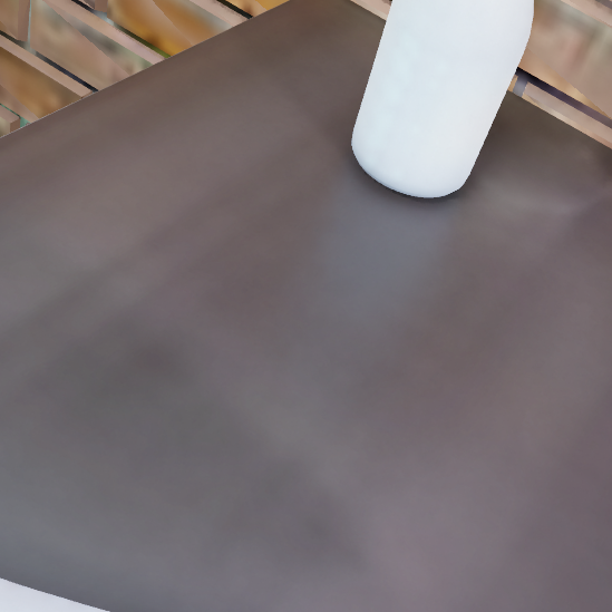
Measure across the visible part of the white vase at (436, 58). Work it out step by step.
True size ≈ 6.2 cm
Edges: (380, 41), (510, 81)
Size in pixels = √((510 − 380)² + (81 − 41)²) = 136 px
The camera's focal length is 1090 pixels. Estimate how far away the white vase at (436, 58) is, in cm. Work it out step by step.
Depth = focal length × true size / size in pixels = 1090 × 6.2 / 136 = 49.7 cm
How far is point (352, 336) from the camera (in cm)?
44.8
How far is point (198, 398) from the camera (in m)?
0.399
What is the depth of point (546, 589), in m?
0.386
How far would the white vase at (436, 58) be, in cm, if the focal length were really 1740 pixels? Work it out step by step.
Depth = focal length × true size / size in pixels = 1740 × 6.2 / 136 = 79.3 cm
